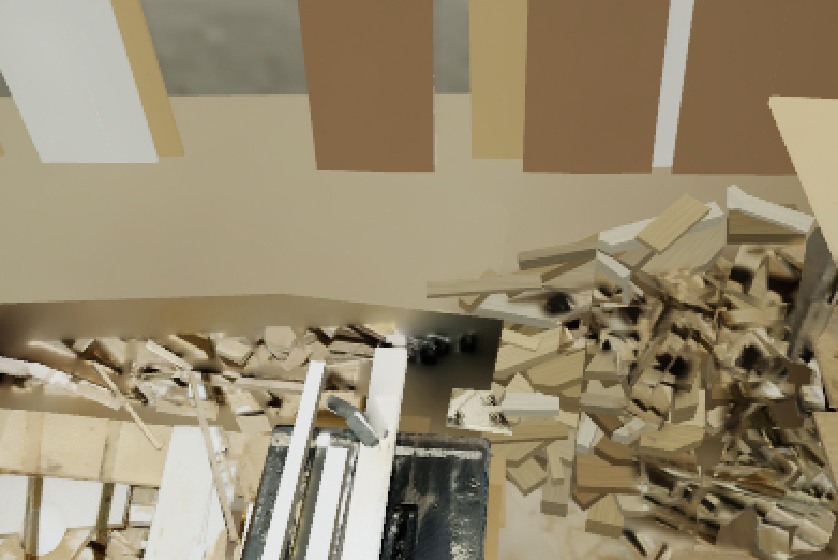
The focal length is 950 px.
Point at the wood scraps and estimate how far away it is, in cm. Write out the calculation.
Position in the image: (691, 297)
Edge pixels: (638, 289), (715, 294)
Size in the image = √((715 − 638)² + (294 − 289)²) = 77 px
Real size ≈ 16.6 cm
Distance = focal length × real size / size in the image = 950 × 16.6 / 77 = 204.8 cm
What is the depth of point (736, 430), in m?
2.157
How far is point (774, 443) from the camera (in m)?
2.122
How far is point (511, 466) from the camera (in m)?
2.161
